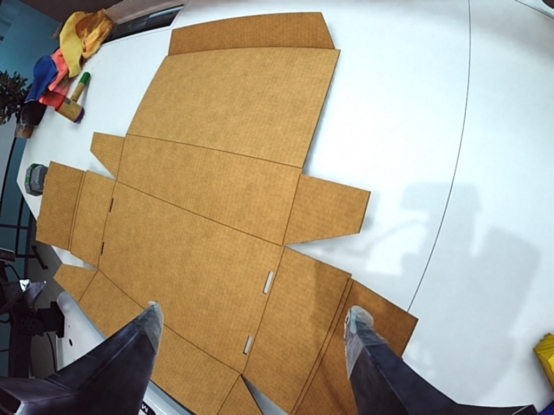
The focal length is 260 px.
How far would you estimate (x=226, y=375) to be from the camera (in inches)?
10.22

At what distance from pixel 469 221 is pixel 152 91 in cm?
46.7

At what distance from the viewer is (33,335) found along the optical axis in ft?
1.170

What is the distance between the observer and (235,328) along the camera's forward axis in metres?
0.269

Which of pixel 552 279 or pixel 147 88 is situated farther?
pixel 147 88

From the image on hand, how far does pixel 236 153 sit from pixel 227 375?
0.258 metres

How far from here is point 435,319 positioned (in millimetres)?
199

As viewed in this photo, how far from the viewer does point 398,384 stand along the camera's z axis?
2.33 inches

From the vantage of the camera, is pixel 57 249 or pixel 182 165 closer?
pixel 182 165

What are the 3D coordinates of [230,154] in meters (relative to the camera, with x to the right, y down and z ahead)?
(-0.052, -0.059, 0.284)

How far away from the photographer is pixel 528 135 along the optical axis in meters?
0.176

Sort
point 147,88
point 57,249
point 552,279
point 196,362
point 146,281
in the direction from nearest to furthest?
point 552,279 < point 196,362 < point 146,281 < point 147,88 < point 57,249

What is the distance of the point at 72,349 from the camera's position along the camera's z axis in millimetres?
417

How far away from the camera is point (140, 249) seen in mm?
338

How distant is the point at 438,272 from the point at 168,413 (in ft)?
1.452

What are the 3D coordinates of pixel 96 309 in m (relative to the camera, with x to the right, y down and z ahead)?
(-0.294, 0.166, 0.333)

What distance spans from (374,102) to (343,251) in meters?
0.156
